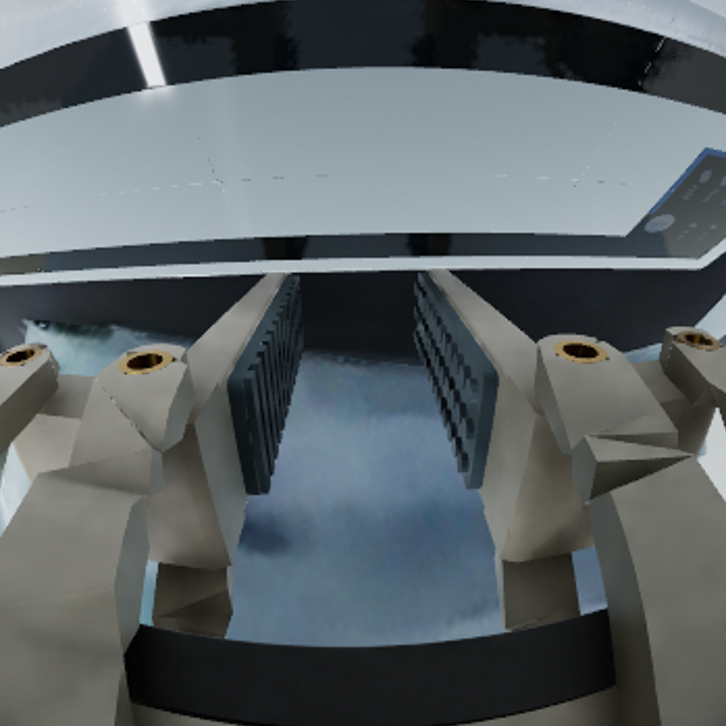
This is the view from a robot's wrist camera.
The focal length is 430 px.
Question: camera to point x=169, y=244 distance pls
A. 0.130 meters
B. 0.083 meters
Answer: B

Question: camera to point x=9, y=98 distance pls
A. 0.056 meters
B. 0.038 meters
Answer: B

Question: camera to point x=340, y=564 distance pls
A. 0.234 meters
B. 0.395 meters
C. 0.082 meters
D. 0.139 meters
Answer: C

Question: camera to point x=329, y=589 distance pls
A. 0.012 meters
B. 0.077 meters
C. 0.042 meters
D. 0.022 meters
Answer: B

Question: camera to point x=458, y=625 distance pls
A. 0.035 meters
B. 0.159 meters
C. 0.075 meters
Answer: C

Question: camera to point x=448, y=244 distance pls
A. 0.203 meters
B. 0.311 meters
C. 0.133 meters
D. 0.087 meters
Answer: D

